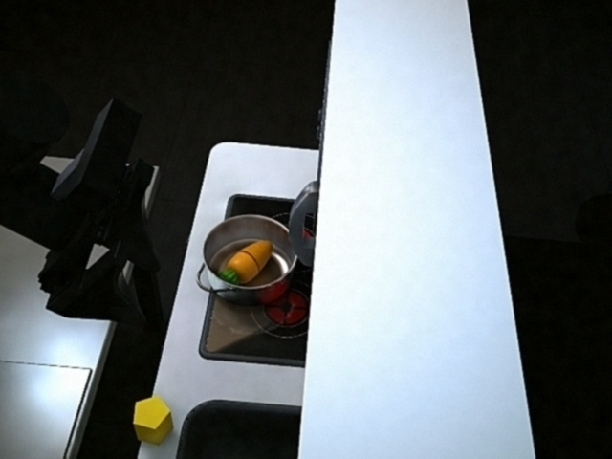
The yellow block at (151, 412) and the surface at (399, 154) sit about 42.1 cm from each other.
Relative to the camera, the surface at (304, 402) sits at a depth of 39.2 cm.
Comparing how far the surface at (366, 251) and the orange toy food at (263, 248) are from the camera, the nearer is the surface at (366, 251).
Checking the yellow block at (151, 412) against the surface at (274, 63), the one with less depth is the yellow block at (151, 412).
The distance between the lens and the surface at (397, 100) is 57.4 cm.
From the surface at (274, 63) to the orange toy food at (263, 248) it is 137.1 cm.
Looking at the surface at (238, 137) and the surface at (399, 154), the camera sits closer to the surface at (399, 154).
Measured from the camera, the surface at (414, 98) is 57.8 cm away.
